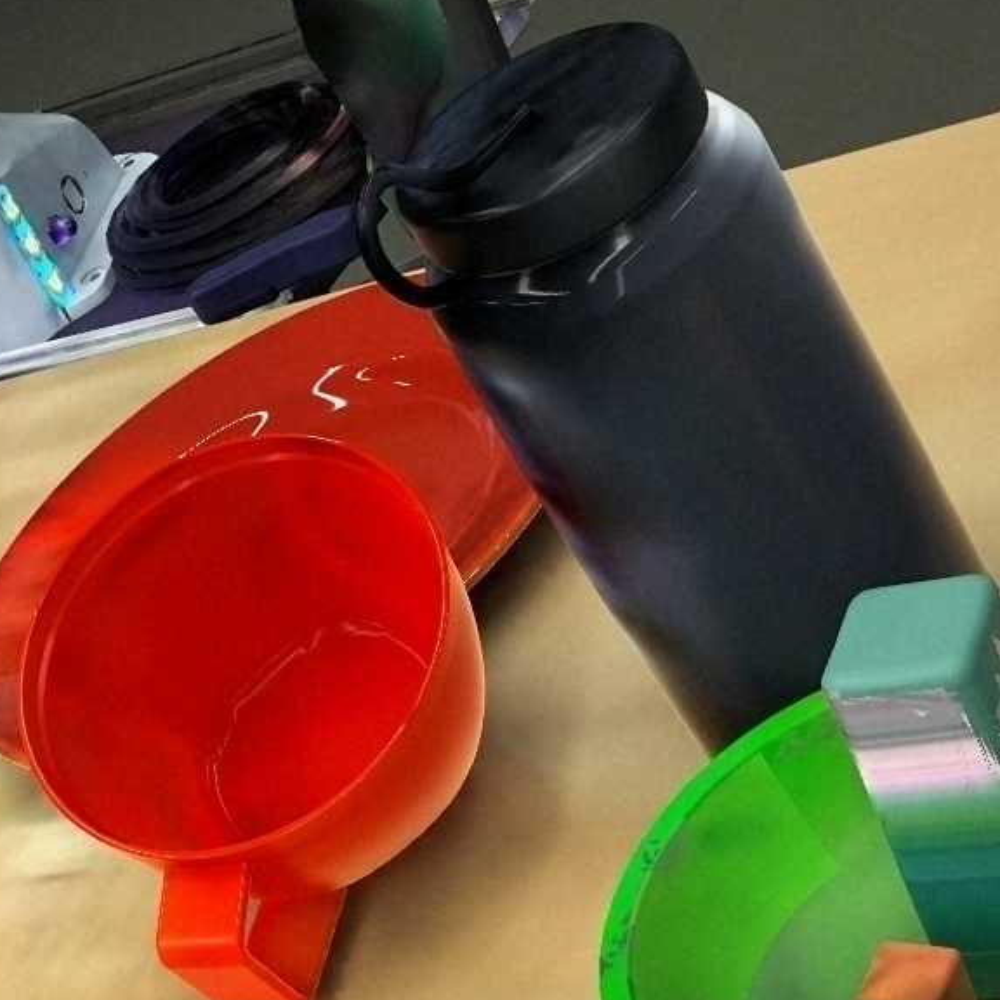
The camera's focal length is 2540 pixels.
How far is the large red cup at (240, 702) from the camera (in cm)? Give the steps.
Physical size ≈ 13.8 cm
Edge pixels: (131, 859), (400, 474)
Apparent size = sqrt((400 - 131)^2 + (859 - 474)^2) = 470 px
Distance = focal length * physical size / apparent size = 2540 * 13.8 / 470 = 74.6 cm
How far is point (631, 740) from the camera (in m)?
0.756
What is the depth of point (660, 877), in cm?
61.2
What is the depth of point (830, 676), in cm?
55.1
